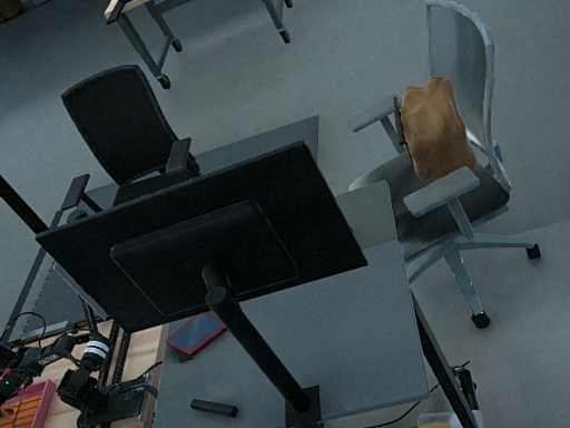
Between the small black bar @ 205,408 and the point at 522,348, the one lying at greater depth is the point at 522,348.
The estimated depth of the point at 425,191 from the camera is 2.12 m.
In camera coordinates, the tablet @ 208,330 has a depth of 1.62 m.
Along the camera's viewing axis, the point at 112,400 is 1.88 m out.
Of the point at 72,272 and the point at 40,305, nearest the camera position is the point at 72,272.
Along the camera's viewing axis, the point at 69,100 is 3.22 m out.
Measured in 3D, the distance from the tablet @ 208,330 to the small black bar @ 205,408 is 0.23 m.
